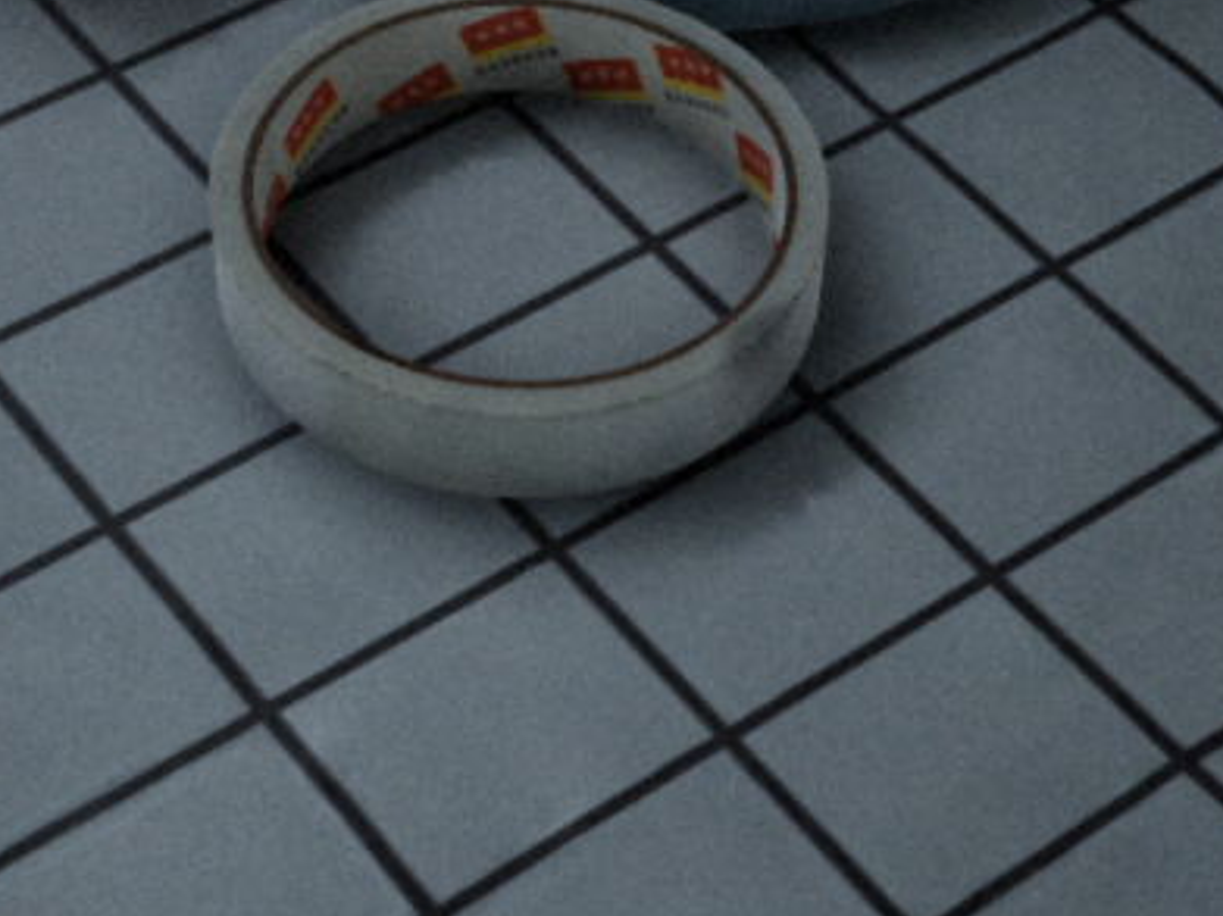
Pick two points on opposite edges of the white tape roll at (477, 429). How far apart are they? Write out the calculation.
True size ~ 8.7 cm
Edges: (212, 237), (824, 237)
Size in pixels = 824 - 212 = 612 px
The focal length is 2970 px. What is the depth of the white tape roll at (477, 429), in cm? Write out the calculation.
Depth = focal length * true size / size in pixels = 2970 * 8.7 / 612 = 42.2 cm
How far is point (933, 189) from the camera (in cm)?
46.1
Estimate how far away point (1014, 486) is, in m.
0.425
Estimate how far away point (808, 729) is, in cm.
39.7
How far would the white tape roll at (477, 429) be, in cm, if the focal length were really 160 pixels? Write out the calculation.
Depth = focal length * true size / size in pixels = 160 * 8.7 / 612 = 2.3 cm
